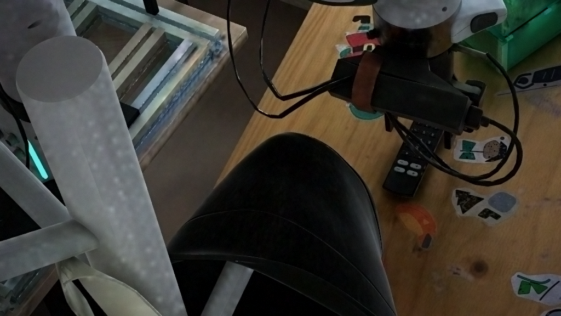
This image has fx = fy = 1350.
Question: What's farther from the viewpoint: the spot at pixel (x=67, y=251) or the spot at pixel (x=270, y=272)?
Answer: The spot at pixel (x=270, y=272).

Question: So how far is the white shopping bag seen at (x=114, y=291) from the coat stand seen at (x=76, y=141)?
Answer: Approximately 0.106 meters.

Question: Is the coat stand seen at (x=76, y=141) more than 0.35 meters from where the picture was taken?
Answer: Yep.

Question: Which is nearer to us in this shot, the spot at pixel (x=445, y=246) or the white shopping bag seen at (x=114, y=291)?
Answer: The white shopping bag seen at (x=114, y=291).

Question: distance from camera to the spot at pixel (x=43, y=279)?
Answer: Approximately 1.743 meters.

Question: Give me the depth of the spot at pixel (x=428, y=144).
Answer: Approximately 1.506 meters.

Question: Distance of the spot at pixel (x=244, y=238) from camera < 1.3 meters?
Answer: Yep.

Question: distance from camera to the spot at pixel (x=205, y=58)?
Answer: Approximately 1.921 meters.

